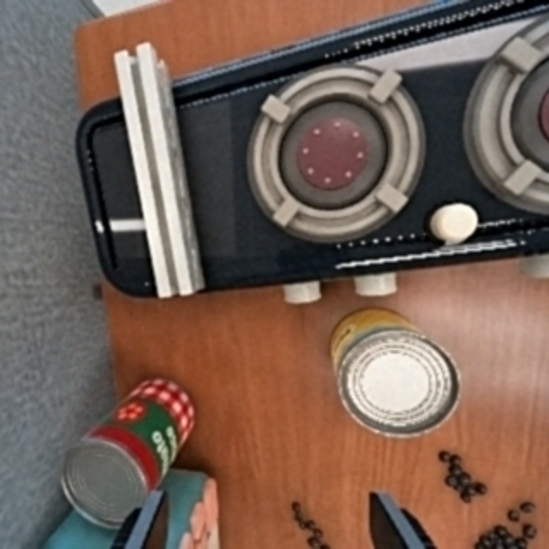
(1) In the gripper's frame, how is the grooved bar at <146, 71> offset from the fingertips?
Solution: 6.2cm to the left / 20.8cm up / 1.9cm forward.
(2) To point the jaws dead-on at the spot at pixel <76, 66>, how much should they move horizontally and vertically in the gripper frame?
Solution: 16.1cm to the left / 28.6cm up.
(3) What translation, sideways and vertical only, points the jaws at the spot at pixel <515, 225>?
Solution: 13.0cm to the right / 12.7cm up.
